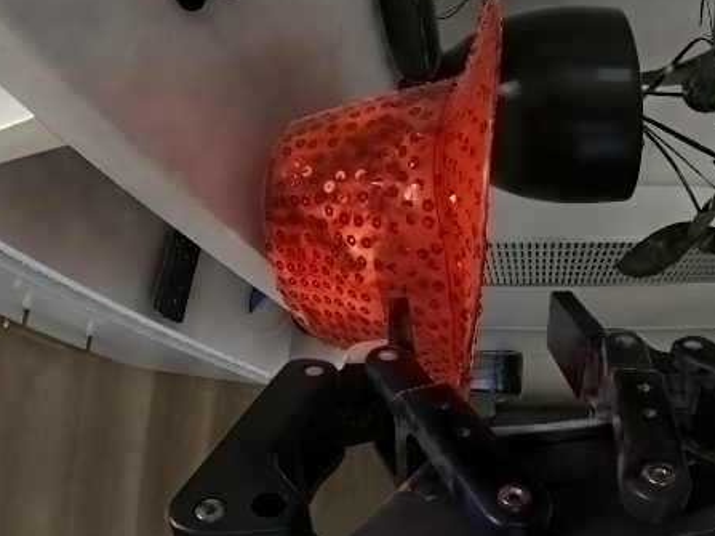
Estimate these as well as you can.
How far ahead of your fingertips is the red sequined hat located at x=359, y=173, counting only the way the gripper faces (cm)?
Approx. 3.7 centimeters
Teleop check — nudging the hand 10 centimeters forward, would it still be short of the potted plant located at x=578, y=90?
Yes
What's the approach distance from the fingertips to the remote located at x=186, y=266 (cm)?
Approx. 26.7 centimeters
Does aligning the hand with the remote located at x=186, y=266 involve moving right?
No
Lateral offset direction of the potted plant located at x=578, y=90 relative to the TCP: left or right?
Right
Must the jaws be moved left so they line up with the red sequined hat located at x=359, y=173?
Yes
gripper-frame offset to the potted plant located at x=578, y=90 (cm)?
14.2 centimeters right, then 8.2 centimeters up, then 29.2 centimeters forward
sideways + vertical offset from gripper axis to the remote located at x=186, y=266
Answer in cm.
21.7 centimeters left, then 7.6 centimeters down
